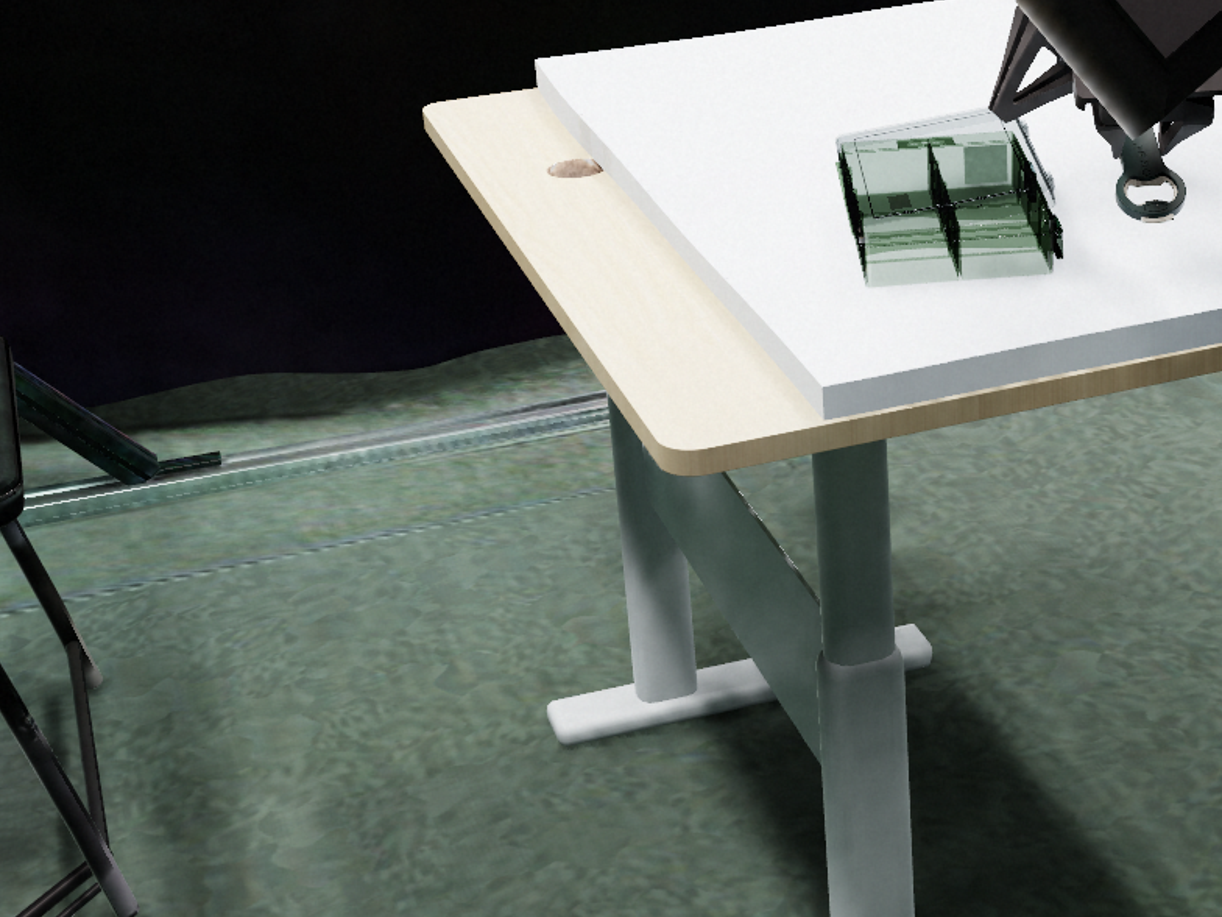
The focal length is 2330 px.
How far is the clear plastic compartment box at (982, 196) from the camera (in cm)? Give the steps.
Physical size ≈ 13.8 cm
Edges: (849, 222), (1055, 183)
Size in pixels = √((1055 - 849)² + (222 - 183)²) = 210 px
Distance from the camera = focal length × physical size / size in pixels = 2330 × 13.8 / 210 = 153.1 cm
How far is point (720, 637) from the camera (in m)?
2.395
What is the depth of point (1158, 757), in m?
2.149
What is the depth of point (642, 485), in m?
2.150
